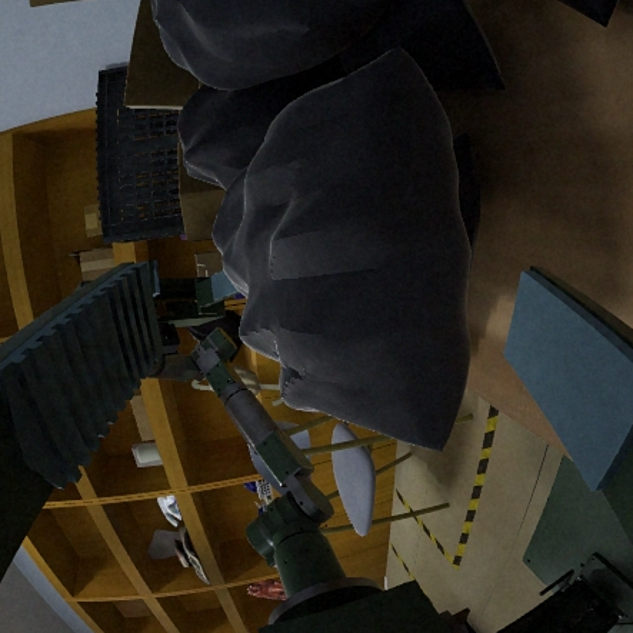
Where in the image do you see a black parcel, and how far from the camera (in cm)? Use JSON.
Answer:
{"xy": [340, 160], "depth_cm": 11.1}

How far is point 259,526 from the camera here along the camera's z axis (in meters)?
0.561

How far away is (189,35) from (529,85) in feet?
0.571

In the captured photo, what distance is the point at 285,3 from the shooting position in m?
0.112

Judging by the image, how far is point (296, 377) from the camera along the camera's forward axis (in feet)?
0.425

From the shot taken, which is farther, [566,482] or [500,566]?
[500,566]

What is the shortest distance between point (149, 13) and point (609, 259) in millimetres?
378

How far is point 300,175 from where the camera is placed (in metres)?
0.126

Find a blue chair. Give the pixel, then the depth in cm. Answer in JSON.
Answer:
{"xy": [360, 497], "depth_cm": 119.3}

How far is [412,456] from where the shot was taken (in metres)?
1.766

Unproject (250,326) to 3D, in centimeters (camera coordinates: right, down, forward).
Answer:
(-2.9, 0.4, 16.4)

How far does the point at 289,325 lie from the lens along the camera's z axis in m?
0.128

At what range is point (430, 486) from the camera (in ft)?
5.299

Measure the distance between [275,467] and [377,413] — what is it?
0.547 meters

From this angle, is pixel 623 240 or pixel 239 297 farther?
pixel 239 297

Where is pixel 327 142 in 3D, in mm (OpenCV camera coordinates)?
(4, -58, 116)

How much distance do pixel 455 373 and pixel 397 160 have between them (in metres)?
0.070

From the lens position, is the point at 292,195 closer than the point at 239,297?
Yes

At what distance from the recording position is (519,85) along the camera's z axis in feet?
0.426
